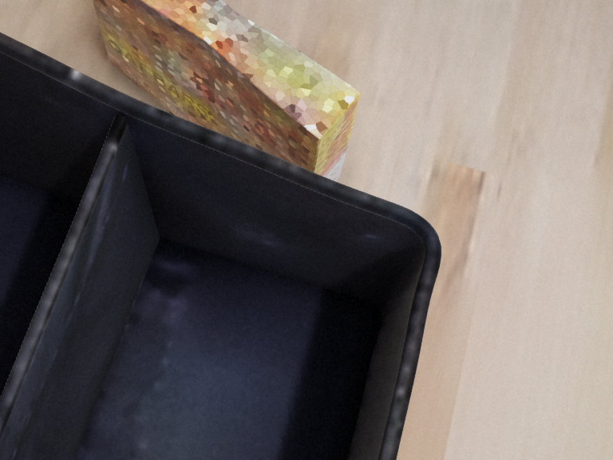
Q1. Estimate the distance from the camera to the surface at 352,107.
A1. 19.6 inches

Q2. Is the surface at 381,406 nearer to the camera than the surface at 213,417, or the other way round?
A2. The surface at 381,406

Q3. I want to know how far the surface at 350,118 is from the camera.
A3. 20.2 inches

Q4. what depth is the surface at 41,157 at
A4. 20.6 inches

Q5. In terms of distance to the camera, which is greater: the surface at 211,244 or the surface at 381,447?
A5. The surface at 211,244

